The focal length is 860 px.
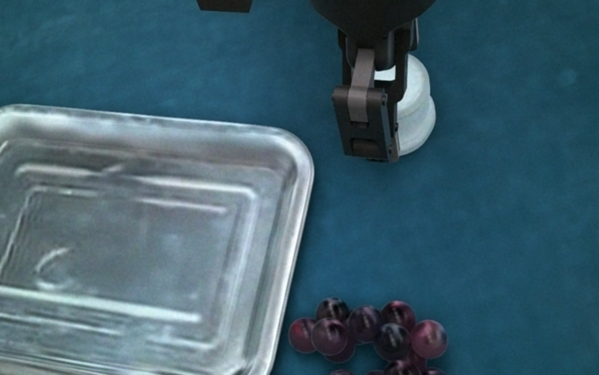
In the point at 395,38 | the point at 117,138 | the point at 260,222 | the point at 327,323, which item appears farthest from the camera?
the point at 117,138

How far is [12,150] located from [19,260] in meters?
0.09

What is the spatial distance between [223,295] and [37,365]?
119 millimetres

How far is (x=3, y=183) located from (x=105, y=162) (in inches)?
2.94

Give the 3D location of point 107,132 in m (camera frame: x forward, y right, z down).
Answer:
(0.596, -0.133, -0.038)

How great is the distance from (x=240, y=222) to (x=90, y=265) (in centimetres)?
10.2

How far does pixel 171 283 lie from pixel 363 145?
164 millimetres

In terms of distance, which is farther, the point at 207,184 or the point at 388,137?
the point at 207,184

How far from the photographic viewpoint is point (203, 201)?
569 millimetres

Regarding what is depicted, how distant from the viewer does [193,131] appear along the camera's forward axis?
57.7cm

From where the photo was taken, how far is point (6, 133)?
2.021ft

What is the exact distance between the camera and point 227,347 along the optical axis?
52.0 cm

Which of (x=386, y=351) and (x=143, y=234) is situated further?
(x=143, y=234)

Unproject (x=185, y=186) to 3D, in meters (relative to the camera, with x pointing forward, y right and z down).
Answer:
(0.577, -0.077, -0.001)

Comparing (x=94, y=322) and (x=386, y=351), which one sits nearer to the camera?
(x=386, y=351)

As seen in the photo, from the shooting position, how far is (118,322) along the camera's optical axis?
21.25 inches

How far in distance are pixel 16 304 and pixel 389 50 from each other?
0.30 m

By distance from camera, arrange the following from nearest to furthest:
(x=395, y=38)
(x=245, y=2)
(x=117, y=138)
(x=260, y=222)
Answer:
(x=245, y=2) < (x=395, y=38) < (x=260, y=222) < (x=117, y=138)

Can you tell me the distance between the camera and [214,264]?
1.795 feet

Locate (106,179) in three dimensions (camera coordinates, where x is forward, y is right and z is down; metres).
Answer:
(0.591, -0.133, -0.006)

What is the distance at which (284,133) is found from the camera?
56.3 cm

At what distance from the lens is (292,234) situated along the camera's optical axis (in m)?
0.53

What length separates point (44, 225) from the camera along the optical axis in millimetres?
582
